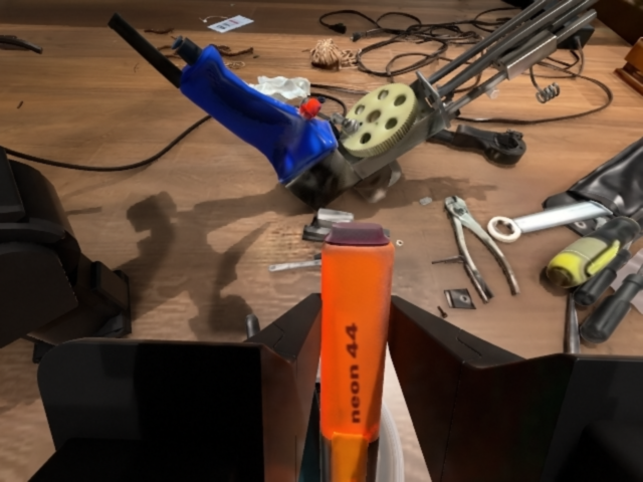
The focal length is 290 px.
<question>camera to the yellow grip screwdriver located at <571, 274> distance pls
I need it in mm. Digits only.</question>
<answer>258</answer>
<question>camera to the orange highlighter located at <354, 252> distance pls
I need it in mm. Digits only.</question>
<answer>89</answer>
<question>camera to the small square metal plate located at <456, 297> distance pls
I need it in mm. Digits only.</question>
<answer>268</answer>
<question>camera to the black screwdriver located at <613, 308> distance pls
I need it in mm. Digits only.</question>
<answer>247</answer>
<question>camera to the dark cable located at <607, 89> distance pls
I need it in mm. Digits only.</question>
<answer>482</answer>
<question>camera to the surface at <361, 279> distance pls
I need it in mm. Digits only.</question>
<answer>91</answer>
